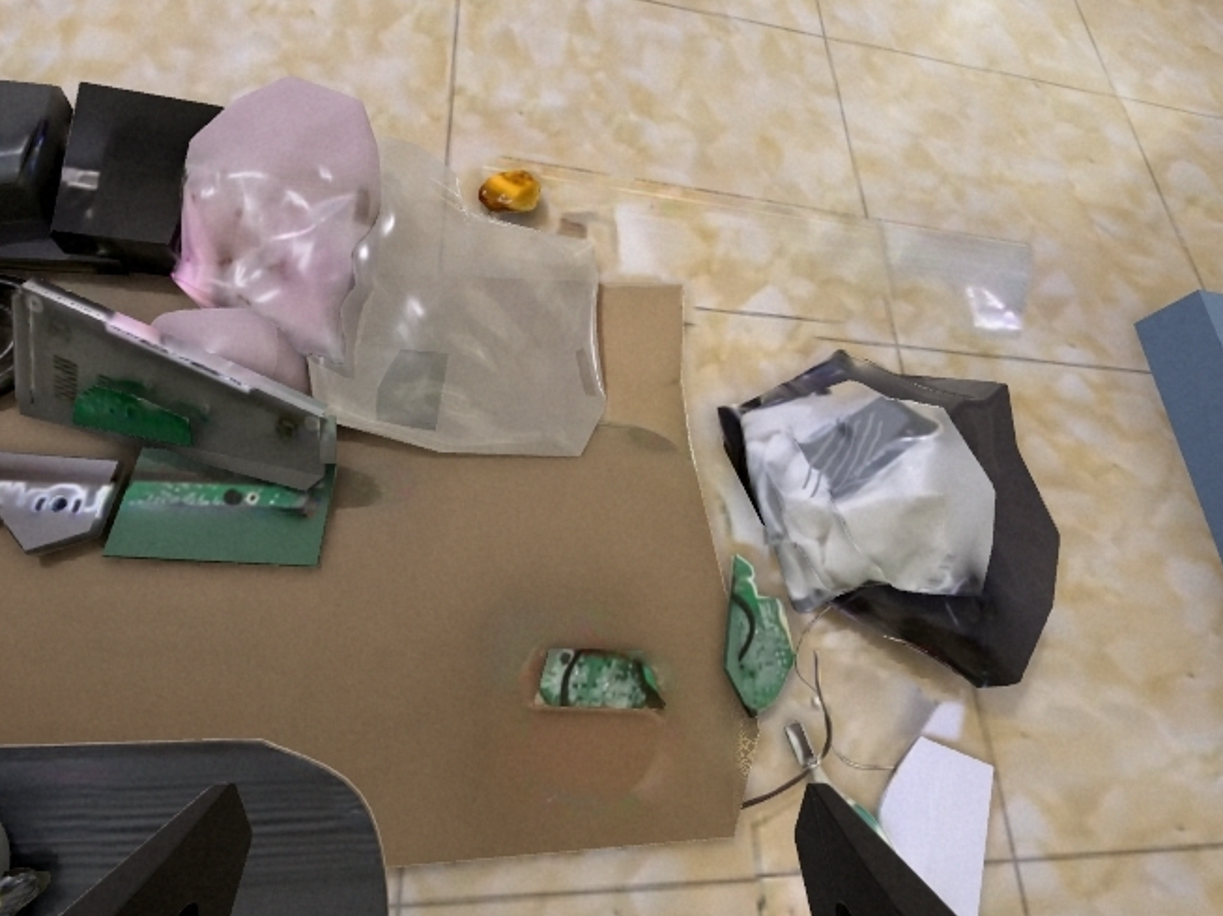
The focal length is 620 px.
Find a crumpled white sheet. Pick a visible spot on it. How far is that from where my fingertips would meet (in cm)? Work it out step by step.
Where the fingertips would meet: at (522, 804), depth ≈ 10.1 cm
Crumpled white sheet: at (904, 464), depth ≈ 52.5 cm
Forward = object depth - fingertip depth = 52.5 - 10.1 = 42.4 cm
Right of the fingertips ≈ 29.6 cm
Down from the fingertips ≈ -5.3 cm
Total distance = sqrt(forward^2 + right^2 + down^2) = sqrt(42.4^2 + 29.6^2 + (-5.3)^2) = 52.0 cm
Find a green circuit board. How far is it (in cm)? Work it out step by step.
Position in the image: (180, 511)
Edge pixels: (215, 562), (224, 469)
Size in the image = sqrt((224 - 215)^2 + (562 - 469)^2) = 93 px
Real size ≈ 7.1 cm
Depth = focal length * real size / size in the image = 620 * 7.1 / 93 = 47.3 cm
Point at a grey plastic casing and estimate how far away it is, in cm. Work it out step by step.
Position in the image: (88, 359)
Edge pixels: (13, 338), (325, 472)
Size in the image = sqrt((325 - 13)^2 + (472 - 338)^2) = 340 px
Real size ≈ 23.4 cm
Depth = focal length * real size / size in the image = 620 * 23.4 / 340 = 42.7 cm
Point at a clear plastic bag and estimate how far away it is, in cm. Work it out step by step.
Position in the image: (442, 344)
Edge pixels: (355, 276), (598, 355)
Size in the image = sqrt((598 - 355)^2 + (355 - 276)^2) = 256 px
Real size ≈ 22.2 cm
Depth = focal length * real size / size in the image = 620 * 22.2 / 256 = 53.8 cm
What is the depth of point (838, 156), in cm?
76.6
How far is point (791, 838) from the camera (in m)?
0.480
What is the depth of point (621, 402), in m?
0.579
